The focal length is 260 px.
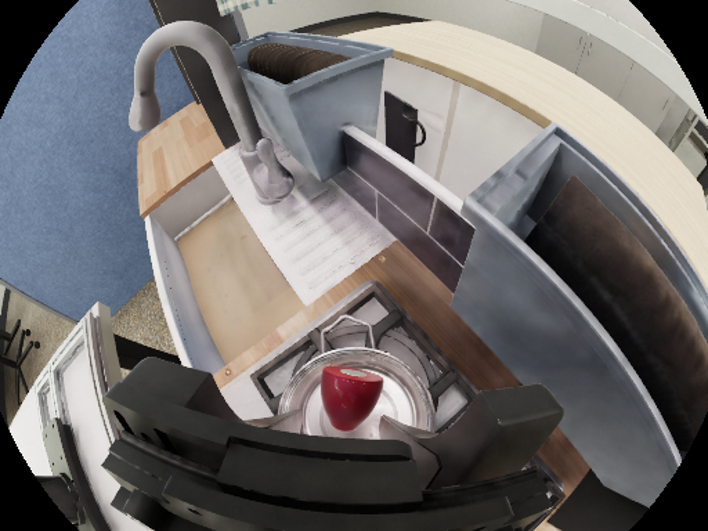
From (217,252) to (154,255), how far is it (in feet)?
0.386

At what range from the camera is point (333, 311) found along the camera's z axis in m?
0.225

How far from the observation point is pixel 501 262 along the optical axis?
0.090 m

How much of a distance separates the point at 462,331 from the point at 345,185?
199 mm

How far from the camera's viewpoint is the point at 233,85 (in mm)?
180

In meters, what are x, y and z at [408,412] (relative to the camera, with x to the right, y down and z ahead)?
(0.038, 0.103, 0.162)

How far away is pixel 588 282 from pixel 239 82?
0.296 m

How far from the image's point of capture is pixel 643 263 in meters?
0.072

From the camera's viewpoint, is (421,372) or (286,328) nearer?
(421,372)

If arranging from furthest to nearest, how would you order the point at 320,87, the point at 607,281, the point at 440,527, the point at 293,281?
the point at 293,281, the point at 320,87, the point at 607,281, the point at 440,527

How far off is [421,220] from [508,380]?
16.2 centimetres

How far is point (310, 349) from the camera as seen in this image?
198 millimetres

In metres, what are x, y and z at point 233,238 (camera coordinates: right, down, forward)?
(-0.210, -0.047, 0.423)

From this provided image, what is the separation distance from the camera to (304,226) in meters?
0.287

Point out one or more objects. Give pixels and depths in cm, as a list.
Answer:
- red toy vegetable (353, 397): 13.8 cm
- faucet (147, 116): 18.9 cm
- tap lever (275, 180): 24.5 cm

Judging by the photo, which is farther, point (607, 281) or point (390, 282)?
point (390, 282)

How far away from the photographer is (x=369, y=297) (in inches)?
8.78

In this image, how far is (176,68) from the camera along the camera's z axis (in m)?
0.458
